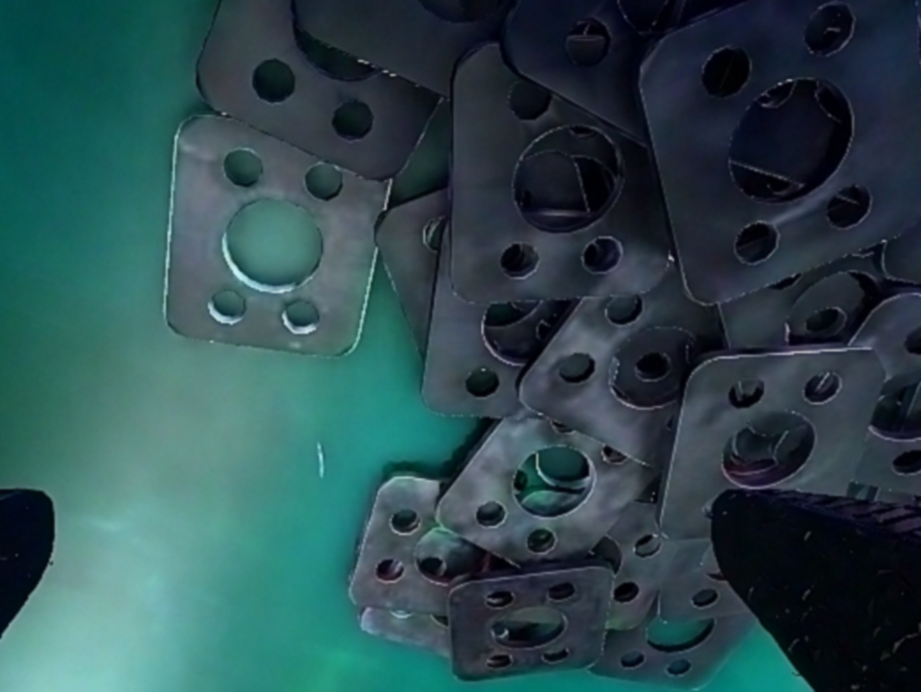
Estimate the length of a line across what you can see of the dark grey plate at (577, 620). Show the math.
Physical size ≈ 5.2 cm
Opposite edges: (448, 630), (608, 610)
Size in the image = sqrt((608 - 448)^2 + (630 - 610)^2) = 161 px
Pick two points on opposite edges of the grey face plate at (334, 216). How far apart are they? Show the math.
Physical size ≈ 5.1 cm
Opposite edges: (169, 218), (375, 259)
Size in the image = sqrt((375 - 169)^2 + (259 - 218)^2) = 210 px
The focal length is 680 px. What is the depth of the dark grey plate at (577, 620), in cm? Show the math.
Depth = focal length * physical size / size in the image = 680 * 5.2 / 161 = 22.0 cm
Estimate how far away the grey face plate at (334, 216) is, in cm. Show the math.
Depth = focal length * physical size / size in the image = 680 * 5.1 / 210 = 16.5 cm
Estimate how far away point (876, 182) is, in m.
0.139
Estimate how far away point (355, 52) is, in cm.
14.0
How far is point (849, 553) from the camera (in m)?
0.071
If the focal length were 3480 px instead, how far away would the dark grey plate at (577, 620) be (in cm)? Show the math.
Depth = focal length * physical size / size in the image = 3480 * 5.2 / 161 = 112.4 cm
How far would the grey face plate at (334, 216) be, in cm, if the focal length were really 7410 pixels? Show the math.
Depth = focal length * physical size / size in the image = 7410 * 5.1 / 210 = 180.0 cm
